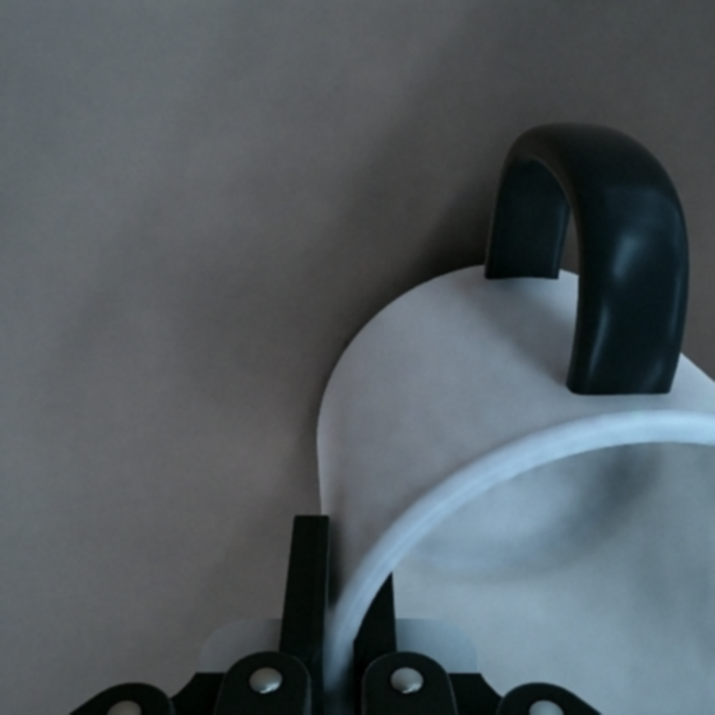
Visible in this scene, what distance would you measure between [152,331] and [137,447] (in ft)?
0.105

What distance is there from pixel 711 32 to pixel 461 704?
0.151 meters

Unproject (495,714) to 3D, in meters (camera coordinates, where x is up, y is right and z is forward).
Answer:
(-0.051, 0.020, 0.123)

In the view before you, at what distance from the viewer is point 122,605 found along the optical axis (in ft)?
0.773

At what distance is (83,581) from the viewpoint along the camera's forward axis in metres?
0.231

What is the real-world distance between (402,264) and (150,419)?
2.88 inches

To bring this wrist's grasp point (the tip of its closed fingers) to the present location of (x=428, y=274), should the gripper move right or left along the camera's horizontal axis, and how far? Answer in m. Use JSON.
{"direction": "right", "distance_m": 0.020}

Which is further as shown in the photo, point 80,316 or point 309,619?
point 80,316

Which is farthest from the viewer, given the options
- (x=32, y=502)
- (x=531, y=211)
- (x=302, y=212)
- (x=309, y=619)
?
(x=32, y=502)

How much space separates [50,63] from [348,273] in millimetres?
78

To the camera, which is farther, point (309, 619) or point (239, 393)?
point (239, 393)

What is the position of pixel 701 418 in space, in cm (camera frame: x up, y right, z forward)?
(-0.8, 4.8, 12.0)

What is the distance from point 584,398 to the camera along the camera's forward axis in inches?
5.15

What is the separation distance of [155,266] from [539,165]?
89 millimetres

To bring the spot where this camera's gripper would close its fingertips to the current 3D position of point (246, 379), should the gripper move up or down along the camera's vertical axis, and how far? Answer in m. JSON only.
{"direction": "up", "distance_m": 0.034}

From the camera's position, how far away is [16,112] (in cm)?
18.2

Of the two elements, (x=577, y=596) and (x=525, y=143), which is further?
(x=577, y=596)

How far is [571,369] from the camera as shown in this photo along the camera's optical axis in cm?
13.3

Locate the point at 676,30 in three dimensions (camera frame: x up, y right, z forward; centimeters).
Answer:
(7.1, 7.0, 18.8)

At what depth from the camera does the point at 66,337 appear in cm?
20.3

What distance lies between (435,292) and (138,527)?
102 mm

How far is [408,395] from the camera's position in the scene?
0.510 ft

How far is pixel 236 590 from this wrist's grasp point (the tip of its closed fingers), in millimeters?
82

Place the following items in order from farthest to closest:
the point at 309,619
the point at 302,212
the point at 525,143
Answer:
the point at 302,212
the point at 525,143
the point at 309,619

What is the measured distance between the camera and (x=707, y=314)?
0.711ft

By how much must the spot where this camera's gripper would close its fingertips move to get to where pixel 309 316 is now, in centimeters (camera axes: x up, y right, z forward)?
(4.9, -0.9, 4.2)

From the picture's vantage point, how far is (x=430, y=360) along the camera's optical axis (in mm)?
161
